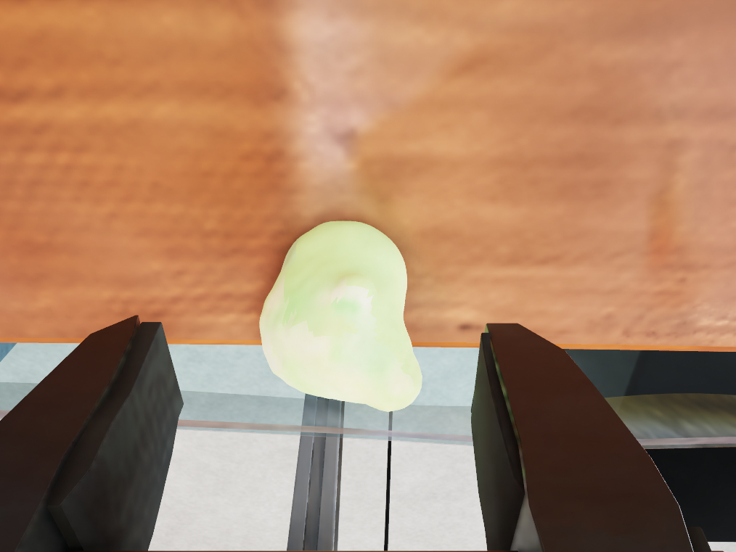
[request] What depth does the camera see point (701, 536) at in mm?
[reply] 74mm
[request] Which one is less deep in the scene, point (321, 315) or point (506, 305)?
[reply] Point (321, 315)
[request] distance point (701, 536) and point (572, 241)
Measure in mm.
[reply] 69mm
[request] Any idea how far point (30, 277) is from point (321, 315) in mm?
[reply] 72mm
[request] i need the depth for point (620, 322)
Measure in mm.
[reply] 144mm
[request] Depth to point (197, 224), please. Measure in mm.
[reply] 129mm
